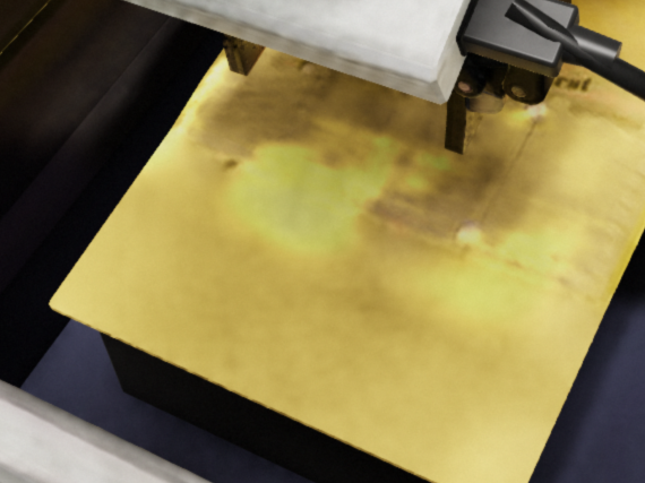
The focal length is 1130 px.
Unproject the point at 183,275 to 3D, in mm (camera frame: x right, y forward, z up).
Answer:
(-57, 466, -14)

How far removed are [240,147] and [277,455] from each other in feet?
0.460

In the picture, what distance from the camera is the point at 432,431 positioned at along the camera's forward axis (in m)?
0.422

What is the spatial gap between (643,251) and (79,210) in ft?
0.944

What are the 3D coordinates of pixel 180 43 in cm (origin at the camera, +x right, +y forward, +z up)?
(-7.4, 58.7, 10.3)

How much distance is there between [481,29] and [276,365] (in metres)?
0.237

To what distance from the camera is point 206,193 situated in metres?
0.491

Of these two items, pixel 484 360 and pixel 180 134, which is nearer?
pixel 484 360

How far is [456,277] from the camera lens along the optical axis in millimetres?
459

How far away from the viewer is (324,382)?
17.19 inches

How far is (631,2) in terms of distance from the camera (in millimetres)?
548

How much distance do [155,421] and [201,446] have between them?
0.027 m

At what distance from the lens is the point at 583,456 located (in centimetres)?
52.4

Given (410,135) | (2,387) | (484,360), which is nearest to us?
(2,387)

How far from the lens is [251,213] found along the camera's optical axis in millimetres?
483

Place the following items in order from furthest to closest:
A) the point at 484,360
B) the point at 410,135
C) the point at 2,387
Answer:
the point at 410,135 > the point at 484,360 > the point at 2,387

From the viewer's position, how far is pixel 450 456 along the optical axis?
41.7 cm

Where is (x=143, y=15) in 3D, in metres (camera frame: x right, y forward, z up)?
(-0.089, 0.555, 0.112)

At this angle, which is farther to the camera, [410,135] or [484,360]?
[410,135]

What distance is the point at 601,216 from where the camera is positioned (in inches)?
18.75

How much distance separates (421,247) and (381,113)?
75 millimetres

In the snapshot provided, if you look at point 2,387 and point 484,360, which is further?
point 484,360

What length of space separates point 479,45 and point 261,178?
0.888 ft
